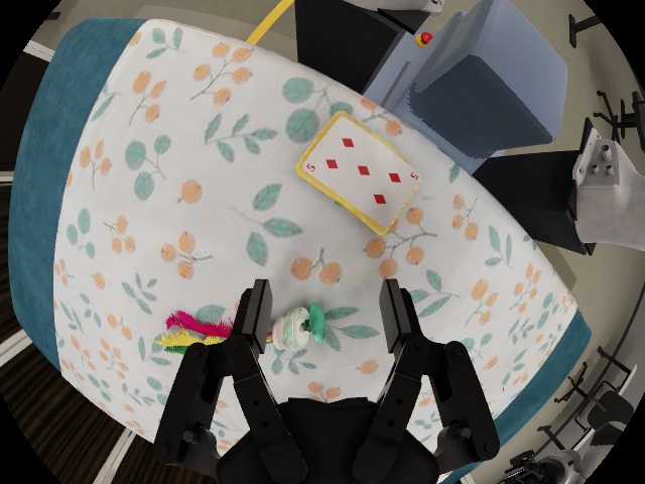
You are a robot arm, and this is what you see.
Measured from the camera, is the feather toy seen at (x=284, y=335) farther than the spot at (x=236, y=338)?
Yep
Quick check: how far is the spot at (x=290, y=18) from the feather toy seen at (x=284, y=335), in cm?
122.0 centimetres
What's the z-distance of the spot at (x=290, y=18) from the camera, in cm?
76.6 centimetres
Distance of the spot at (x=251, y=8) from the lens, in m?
0.735 metres
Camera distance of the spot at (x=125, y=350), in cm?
24.7 centimetres
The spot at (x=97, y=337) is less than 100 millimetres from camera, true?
Nope
